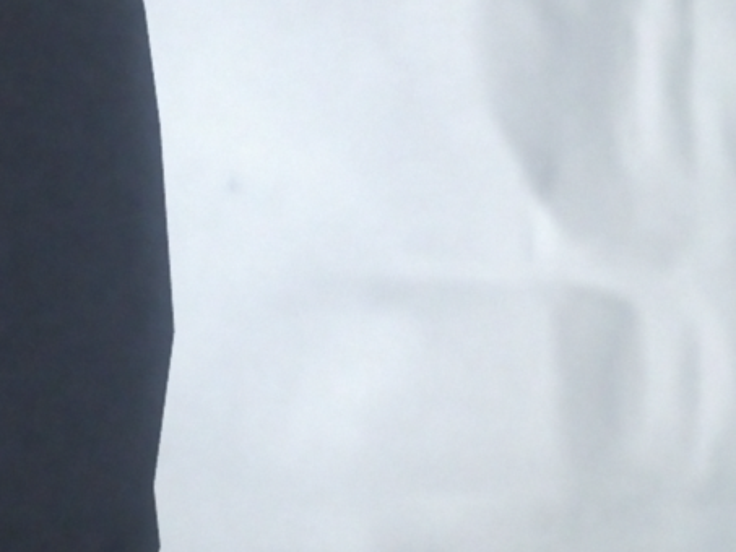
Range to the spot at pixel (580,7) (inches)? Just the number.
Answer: 5.0
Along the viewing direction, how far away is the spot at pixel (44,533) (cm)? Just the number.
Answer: 12.1
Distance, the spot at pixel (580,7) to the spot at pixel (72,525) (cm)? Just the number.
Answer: 7.5
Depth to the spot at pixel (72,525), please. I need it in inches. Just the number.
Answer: 4.8
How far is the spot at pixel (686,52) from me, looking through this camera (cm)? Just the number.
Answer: 12.7
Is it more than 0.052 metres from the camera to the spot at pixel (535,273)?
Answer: yep
